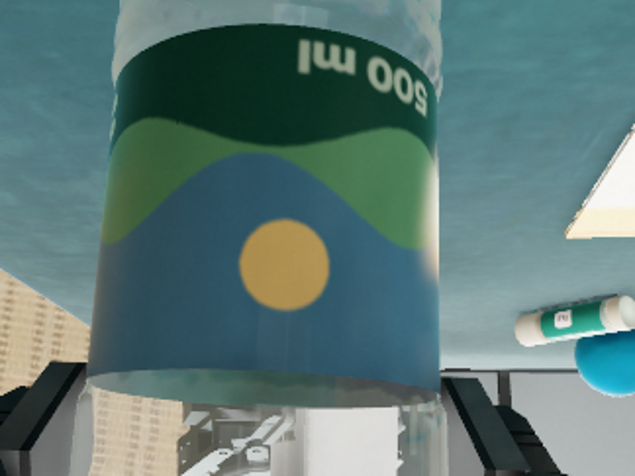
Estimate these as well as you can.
Which one is more in the foreground, the clear water bottle at pixel <255, 384> or the glue stick at pixel <624, 316>?
Answer:
clear water bottle
Which one is more in the foreground, the surface at <481, 159> or the surface at <149, 320>?
Answer:
surface at <149, 320>
Which one is more in the foreground, the surface at <146, 93> or the surface at <20, 114>?
Answer:
surface at <146, 93>
Which one is more in the foreground, the surface at <534, 243> or the surface at <530, 120>?
Answer:
surface at <530, 120>
Give me the range from the camera to the surface at <147, 96>. I need it in inches. Round it. Just the number.
Answer:
5
Give the 3D distance separating the glue stick at pixel <624, 316> and the clear water bottle at pixel <255, 384>. I need it in inches. Round it. Just the number.
Answer:
21
